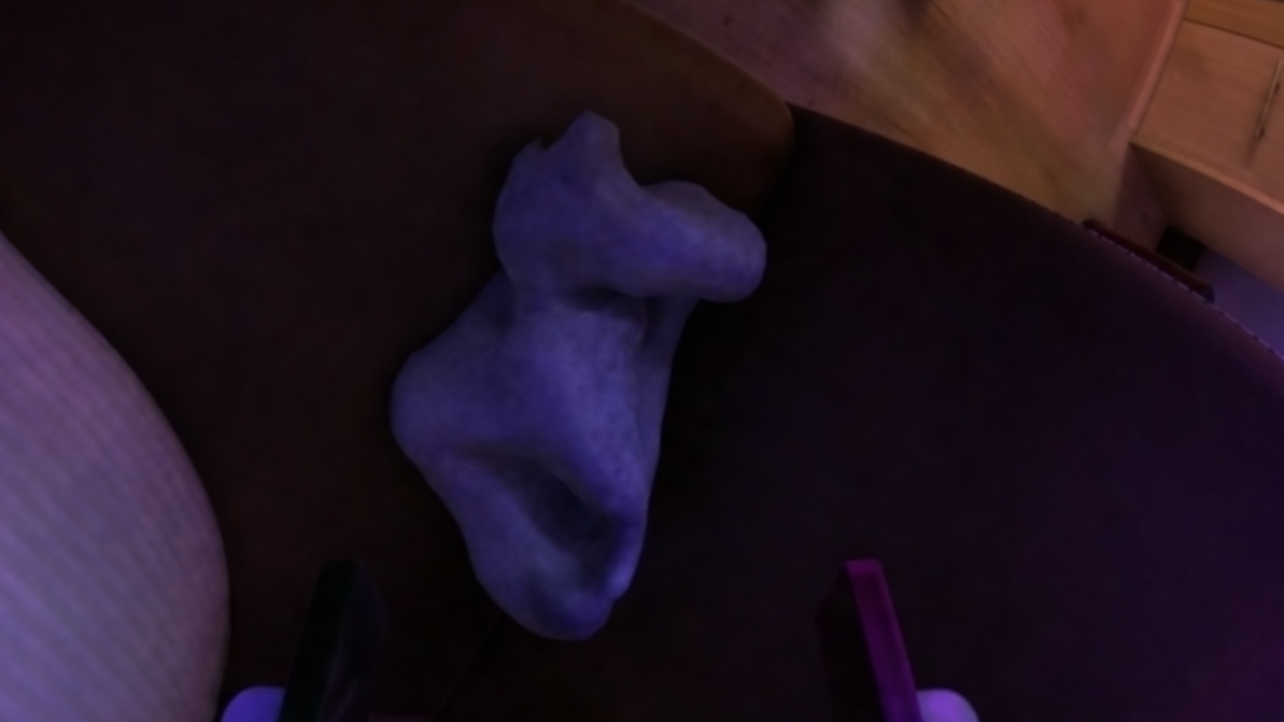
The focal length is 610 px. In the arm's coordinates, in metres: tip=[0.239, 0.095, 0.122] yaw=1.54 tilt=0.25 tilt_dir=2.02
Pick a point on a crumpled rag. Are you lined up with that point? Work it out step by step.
Crumpled rag: at (579, 241)
Where the gripper would land: (535, 322)
Error right in the image ≈ 0.011 m
Error up in the image ≈ 0.030 m
Image right, in the arm's axes = (cos(yaw), sin(yaw)) = (cos(1.54), sin(1.54)) = (0.031, 1.000)
Image up, in the arm's axes = (-sin(yaw), cos(yaw)) = (-1.000, 0.031)
Move = error right * image right + error up * image up = 0.011 * (0.031, 1.000) + 0.030 * (-1.000, 0.031) = (-0.030, 0.012) m
New position = tip + move = (0.239, 0.095) + (-0.030, 0.012) = (0.209, 0.107) m
Length of the move = sqrt((-0.030)^2 + 0.012^2) = 0.032 m
Lined up (within 0.02 m)? 0.032 >= 0.02, so no
